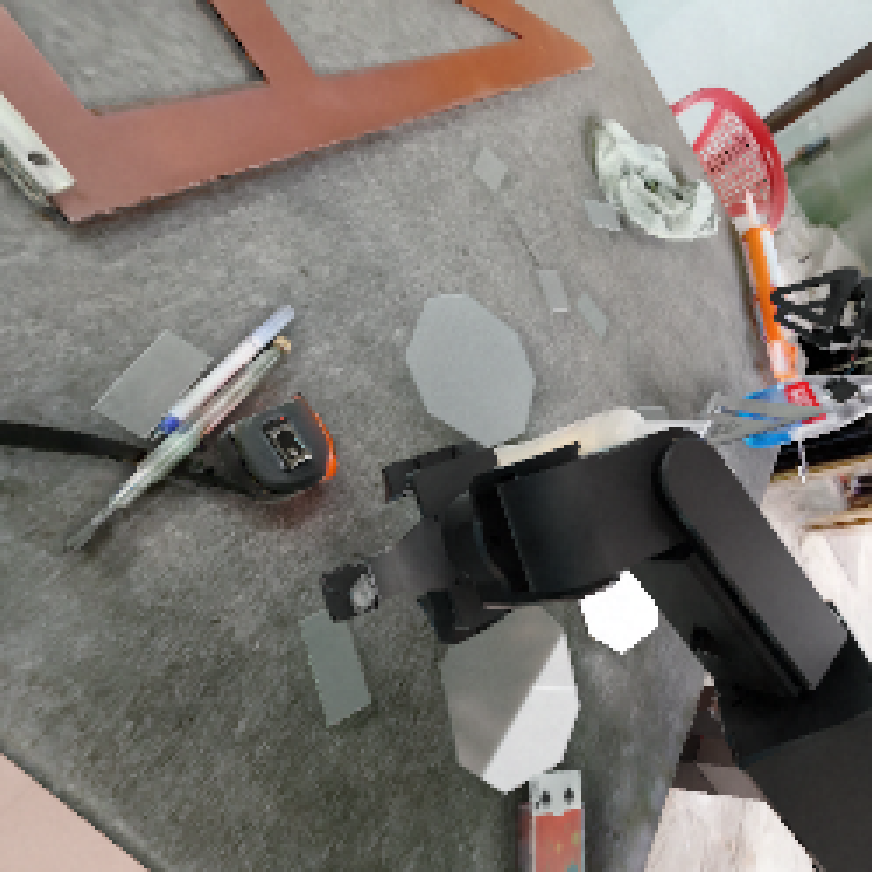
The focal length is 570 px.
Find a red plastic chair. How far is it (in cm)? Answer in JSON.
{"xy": [719, 96], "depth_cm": 170.5}
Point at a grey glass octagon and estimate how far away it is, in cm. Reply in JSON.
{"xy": [492, 372], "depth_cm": 56.3}
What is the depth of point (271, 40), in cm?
48.0
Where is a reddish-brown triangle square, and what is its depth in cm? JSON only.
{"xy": [36, 148], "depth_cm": 33.7}
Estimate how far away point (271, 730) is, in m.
0.359
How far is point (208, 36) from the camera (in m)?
0.454
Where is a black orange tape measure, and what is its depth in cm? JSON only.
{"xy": [278, 471], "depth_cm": 36.7}
